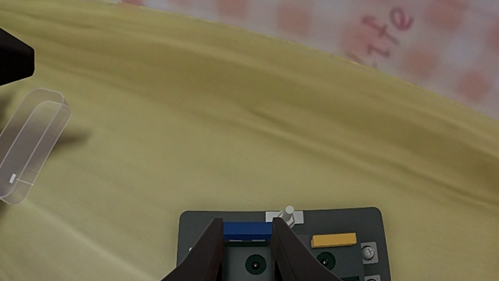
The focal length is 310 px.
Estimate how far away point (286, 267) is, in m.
0.072
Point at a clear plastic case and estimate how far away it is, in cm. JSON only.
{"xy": [21, 137], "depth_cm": 17.0}
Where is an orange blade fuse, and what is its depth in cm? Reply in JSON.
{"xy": [340, 239], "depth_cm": 11.7}
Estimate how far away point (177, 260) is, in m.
0.130
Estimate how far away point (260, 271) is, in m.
0.119
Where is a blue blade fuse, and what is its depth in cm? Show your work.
Location: (265, 233)
Edge pixels: (223, 231), (272, 231)
Size in the image = 272 - 223 = 49 px
Real size ≈ 1.7 cm
Distance from the camera = focal length * real size / size in the image = 310 * 1.7 / 49 = 10.8 cm
